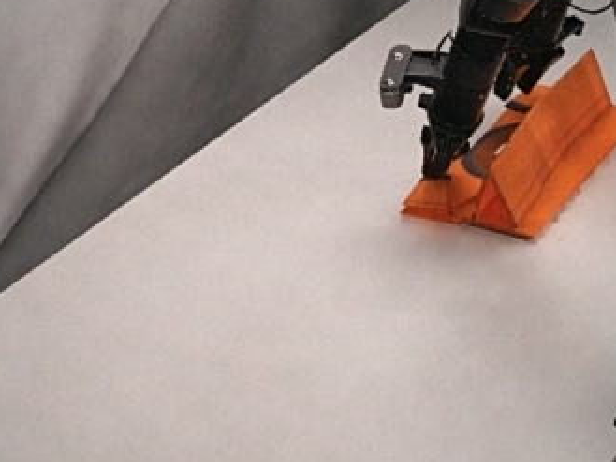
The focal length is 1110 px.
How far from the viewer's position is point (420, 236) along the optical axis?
4.064 ft

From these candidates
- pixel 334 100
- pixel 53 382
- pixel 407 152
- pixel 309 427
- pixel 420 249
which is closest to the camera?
pixel 309 427

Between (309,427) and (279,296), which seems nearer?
(309,427)

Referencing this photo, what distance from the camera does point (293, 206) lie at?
1334 mm

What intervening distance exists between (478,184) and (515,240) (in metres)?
0.107

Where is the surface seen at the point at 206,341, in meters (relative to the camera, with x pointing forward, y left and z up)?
(1.139, 0.104, -0.113)

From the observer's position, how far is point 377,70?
161.4 centimetres

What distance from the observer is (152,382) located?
109.7cm

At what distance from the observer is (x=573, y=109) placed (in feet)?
4.378

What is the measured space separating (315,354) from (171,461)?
0.600ft

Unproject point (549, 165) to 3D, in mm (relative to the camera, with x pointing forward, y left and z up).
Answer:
(1281, -275, 75)

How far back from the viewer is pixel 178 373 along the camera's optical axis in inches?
43.44

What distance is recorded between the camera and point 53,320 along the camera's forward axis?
1.212m

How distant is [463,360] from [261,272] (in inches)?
10.78

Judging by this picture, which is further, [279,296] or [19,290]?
[19,290]

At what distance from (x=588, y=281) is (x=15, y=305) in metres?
0.625

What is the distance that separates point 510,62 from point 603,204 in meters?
0.218

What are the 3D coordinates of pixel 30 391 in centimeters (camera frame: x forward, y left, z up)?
(111.4, 28.0, -16.3)

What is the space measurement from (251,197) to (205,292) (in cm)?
19.5

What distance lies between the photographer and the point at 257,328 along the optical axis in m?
1.145

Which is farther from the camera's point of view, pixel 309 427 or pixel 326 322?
pixel 326 322

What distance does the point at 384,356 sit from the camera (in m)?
1.077

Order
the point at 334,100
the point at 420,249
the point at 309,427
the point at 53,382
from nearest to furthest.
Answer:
the point at 309,427
the point at 53,382
the point at 420,249
the point at 334,100
